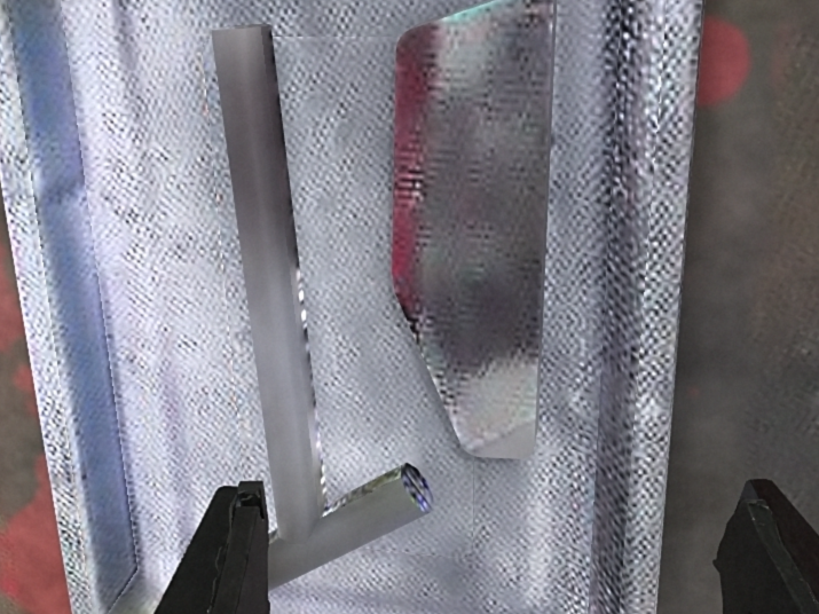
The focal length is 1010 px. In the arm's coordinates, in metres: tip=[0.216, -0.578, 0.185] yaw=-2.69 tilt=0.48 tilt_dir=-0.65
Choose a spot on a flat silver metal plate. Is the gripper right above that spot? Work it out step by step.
Flat silver metal plate: pixel (457, 168)
Spot straight below the gripper: (581, 149)
Gap right in the image ≈ -0.032 m
Gap up in the image ≈ -0.004 m
Image right, in the arm's axes = (cos(yaw), sin(yaw)) = (cos(-2.69), sin(-2.69)) = (-0.900, -0.436)
Image up, in the arm's axes = (-sin(yaw), cos(yaw)) = (0.436, -0.900)
Move = gap right × image right + gap up × image up = -0.032 × (-0.900, -0.436) + (-0.004) × (0.436, -0.900) = (0.027, 0.018) m
Target = tip + move = (0.216, -0.578) + (0.027, 0.018) = (0.243, -0.560) m
Length of the move = √(0.027² + 0.018²) = 0.032 m
Lined up (within 0.02 m)? 0.032 ≥ 0.02, so no
